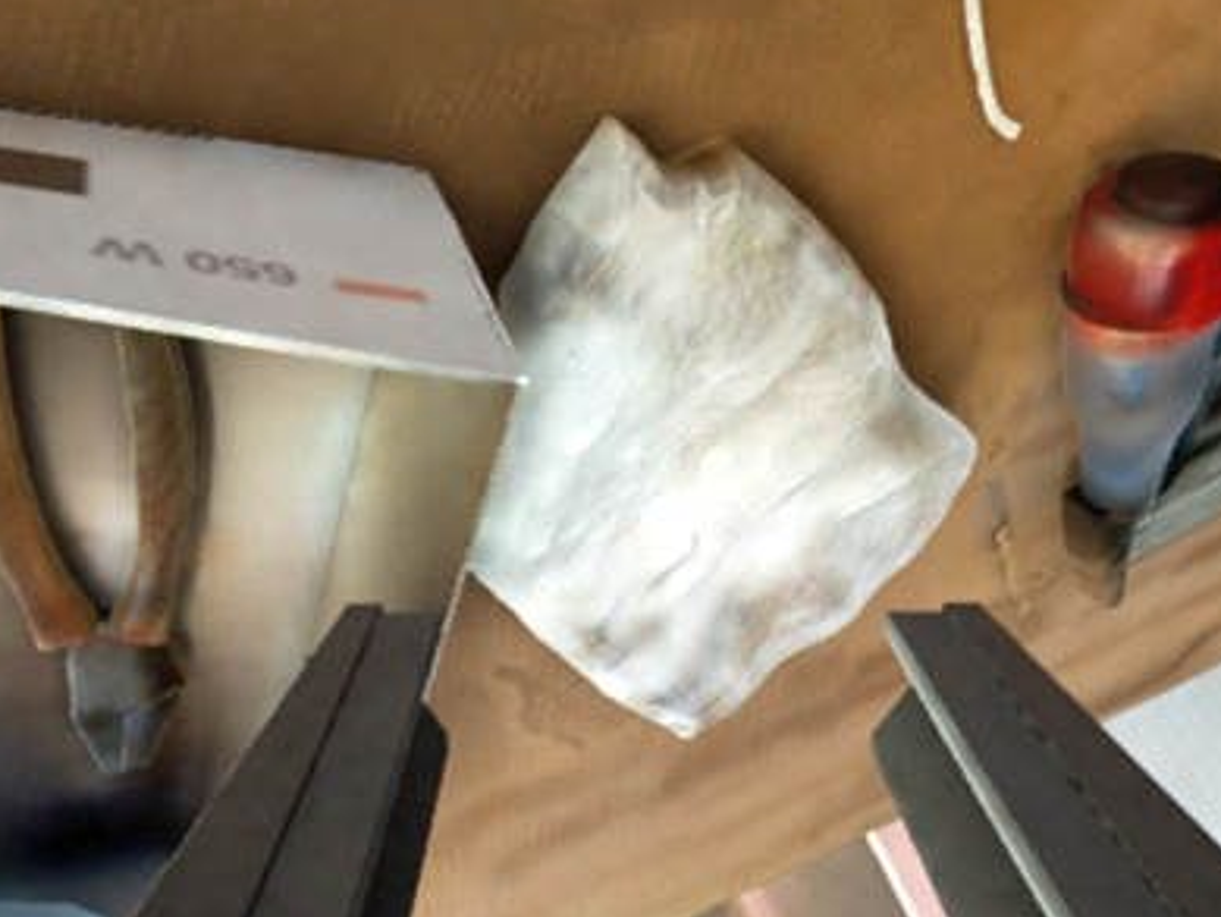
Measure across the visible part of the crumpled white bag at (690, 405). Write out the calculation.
Actual size ≈ 15.9 cm
Endpoints: (499, 598), (845, 251)
Size in pixels = √((845 − 499)² + (598 − 251)²) = 490 px
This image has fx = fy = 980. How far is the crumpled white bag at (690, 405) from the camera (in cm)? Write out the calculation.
Depth = focal length × actual size / size in pixels = 980 × 15.9 / 490 = 31.8 cm
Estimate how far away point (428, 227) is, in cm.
22.1
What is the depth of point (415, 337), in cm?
17.9
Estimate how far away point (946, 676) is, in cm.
11.0
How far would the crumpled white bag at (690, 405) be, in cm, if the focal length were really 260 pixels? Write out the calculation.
Depth = focal length × actual size / size in pixels = 260 × 15.9 / 490 = 8.4 cm
